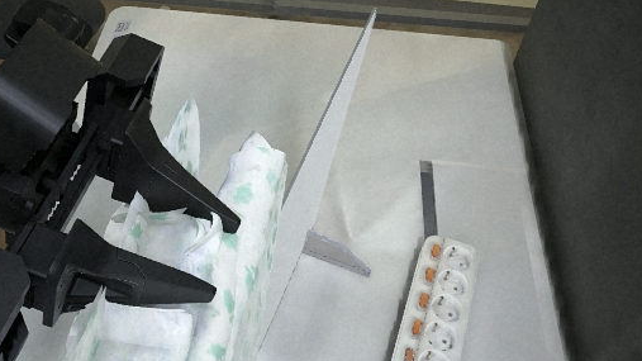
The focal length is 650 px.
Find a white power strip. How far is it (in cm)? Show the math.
Pixel: (433, 335)
Edge pixels: (399, 333), (462, 348)
Apparent size = √((462 - 399)² + (348 - 333)²) = 65 px
True size ≈ 7.7 cm
Depth = focal length × true size / apparent size = 650 × 7.7 / 65 = 77.0 cm
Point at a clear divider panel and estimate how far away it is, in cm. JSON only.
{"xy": [334, 256], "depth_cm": 89.9}
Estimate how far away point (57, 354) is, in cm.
82.1
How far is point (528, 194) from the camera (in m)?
1.004
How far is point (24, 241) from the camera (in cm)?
27.1
